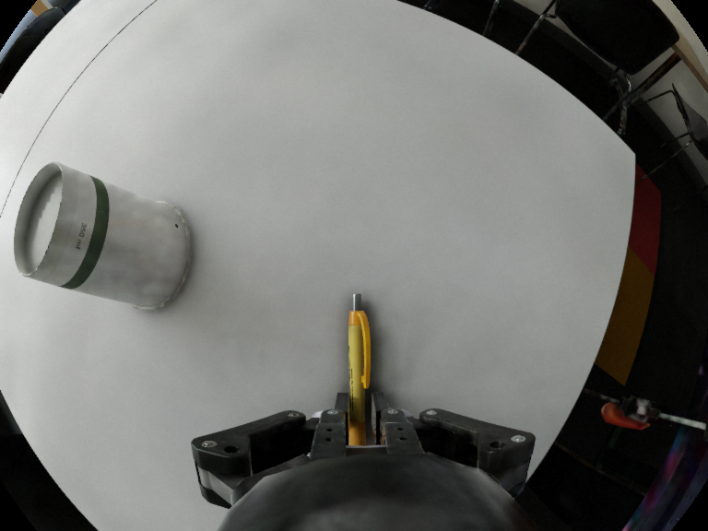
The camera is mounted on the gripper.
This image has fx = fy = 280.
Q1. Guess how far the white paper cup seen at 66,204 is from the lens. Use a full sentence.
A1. The white paper cup seen at 66,204 has a depth from the camera of 3.2 inches.

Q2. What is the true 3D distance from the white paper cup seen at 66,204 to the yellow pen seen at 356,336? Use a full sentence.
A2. The distance separating the white paper cup seen at 66,204 and the yellow pen seen at 356,336 is roughly 6.8 inches.

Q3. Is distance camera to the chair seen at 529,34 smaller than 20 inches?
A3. no

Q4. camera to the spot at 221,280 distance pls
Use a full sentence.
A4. The spot at 221,280 lies at roughly 7.2 inches from the camera.

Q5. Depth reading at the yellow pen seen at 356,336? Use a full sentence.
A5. In camera coordinates, the yellow pen seen at 356,336 has a depth of 6.6 inches.

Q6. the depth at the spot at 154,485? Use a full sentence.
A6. From the viewpoint of this photo, the spot at 154,485 is 6.1 inches away.

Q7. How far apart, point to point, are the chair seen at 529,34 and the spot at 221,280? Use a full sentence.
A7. As the crow flies, the chair seen at 529,34 to the spot at 221,280 is 53.8 inches.

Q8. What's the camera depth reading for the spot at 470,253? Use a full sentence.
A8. Along the camera's viewing axis, the spot at 470,253 is 7.3 inches out.

